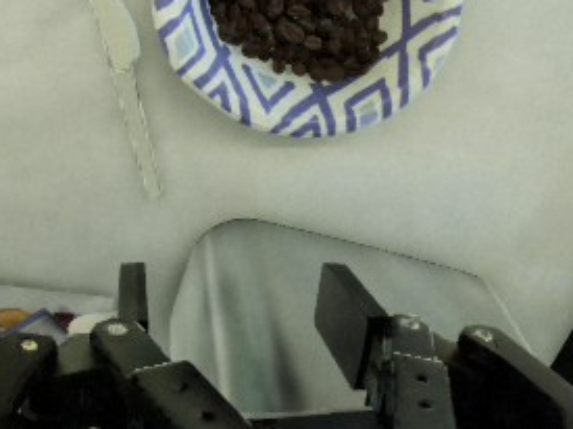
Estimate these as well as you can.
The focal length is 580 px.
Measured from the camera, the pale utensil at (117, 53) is 11.4 in away.
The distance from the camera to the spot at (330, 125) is 11.7 in.
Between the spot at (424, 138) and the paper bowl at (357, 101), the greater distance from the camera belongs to the spot at (424, 138).
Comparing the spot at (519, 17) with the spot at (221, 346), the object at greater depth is the spot at (519, 17).
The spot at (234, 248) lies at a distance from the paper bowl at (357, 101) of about 4.3 in.
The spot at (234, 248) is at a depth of 13.0 in.
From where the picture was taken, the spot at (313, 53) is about 11.9 in away.
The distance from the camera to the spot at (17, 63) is 11.1 in.
